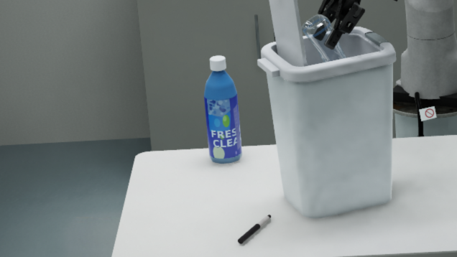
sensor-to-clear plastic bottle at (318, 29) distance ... 4.10 meters
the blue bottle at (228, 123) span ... 0.21 meters
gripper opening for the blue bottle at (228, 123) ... 0.07 meters
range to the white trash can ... 4.11 meters
